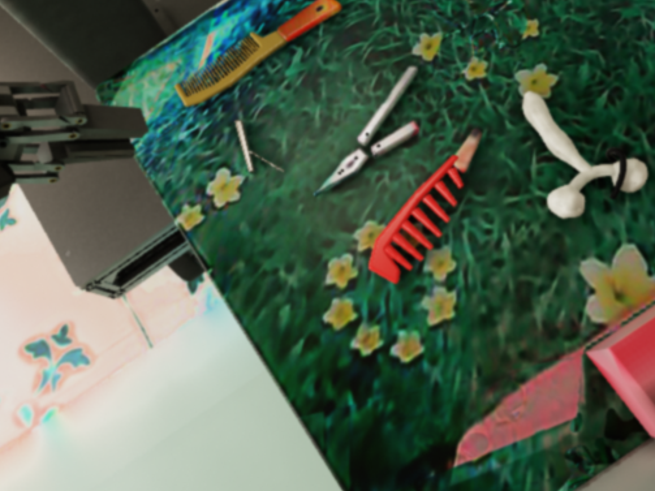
From where this photo was taken, how far away is the multitool pliers at (382, 110)?

0.619m.

The red comb at (379, 252) to the spot at pixel (156, 55), how far?

0.335m.

does the camera sit more than 0.3m from the red comb at (379, 252)
Return a boolean.

True

Judging from the image, how far is the spot at pixel (571, 300) from the multitool pliers at (382, 110)?

0.255m.

Could you work out the distance between the thin beige stick at (246, 156) and the spot at pixel (176, 464)?

0.912m.

Measure how far the spot at pixel (132, 349) and the spot at pixel (582, 404) are from each other.

1.070m.

The spot at pixel (176, 464) is how far from the camera?

1.315m.

Tell me how far into the scene the thin beige stick at (246, 156) sits, measured from the camera.

0.633m.

